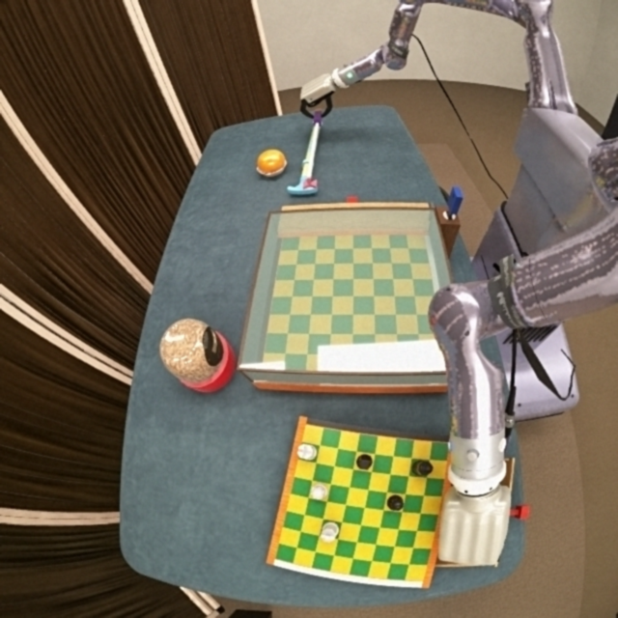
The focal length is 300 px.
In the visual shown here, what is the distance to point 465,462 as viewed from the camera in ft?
0.764

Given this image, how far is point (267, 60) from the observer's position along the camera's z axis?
1.115 meters

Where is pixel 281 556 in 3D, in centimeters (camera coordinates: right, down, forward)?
(-3.8, 34.2, 31.7)

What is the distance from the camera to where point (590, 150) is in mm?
263

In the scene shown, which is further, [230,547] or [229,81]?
[229,81]

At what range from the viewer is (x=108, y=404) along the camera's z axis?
800mm

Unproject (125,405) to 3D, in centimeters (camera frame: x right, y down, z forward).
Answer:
(-64.1, 33.5, 88.1)

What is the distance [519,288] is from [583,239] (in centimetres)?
6.2

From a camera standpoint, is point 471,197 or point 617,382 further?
point 471,197

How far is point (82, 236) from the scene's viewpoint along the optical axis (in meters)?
0.883

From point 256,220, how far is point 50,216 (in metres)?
0.729

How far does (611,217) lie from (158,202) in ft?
4.684

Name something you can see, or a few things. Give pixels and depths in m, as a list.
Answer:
- orange ball [273,160]: 0.725 m
- long thin stick [318,111]: 0.795 m
- case [351,301]: 0.427 m
- jar [199,342]: 0.423 m

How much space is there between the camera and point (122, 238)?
1.123 metres

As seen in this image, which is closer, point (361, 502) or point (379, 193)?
point (361, 502)

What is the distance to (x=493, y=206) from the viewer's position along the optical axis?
5.097ft

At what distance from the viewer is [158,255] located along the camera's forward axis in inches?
52.44

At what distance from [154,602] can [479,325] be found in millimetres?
1235
